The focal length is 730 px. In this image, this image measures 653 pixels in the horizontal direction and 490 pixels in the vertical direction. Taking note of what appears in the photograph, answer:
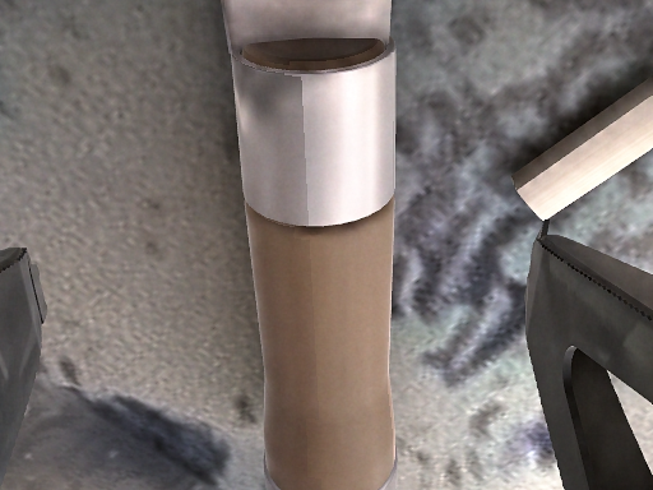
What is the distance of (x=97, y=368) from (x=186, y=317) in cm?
3.4

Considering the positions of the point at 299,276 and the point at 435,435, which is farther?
the point at 435,435

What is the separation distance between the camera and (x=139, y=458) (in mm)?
232

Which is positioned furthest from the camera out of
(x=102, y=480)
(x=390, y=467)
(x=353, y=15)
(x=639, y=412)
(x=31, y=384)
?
(x=102, y=480)

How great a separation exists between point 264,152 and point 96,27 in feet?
0.165

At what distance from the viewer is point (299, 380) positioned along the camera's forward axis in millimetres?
168

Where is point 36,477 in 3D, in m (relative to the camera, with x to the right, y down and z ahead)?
(-0.095, 0.076, 0.238)

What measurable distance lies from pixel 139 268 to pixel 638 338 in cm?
14.3

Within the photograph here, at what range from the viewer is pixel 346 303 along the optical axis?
154mm

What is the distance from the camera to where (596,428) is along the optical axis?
9.3 cm

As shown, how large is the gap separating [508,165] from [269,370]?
75 millimetres

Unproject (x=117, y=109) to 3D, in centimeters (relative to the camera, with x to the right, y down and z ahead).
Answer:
(-4.7, -3.1, 16.6)

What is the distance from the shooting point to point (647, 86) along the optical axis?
6.22 inches

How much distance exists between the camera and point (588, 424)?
0.093m

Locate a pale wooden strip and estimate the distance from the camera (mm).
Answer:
[633,125], 158 mm

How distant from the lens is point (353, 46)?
0.437ft

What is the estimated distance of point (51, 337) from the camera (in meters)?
0.205

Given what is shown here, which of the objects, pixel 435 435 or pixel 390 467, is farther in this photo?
pixel 435 435
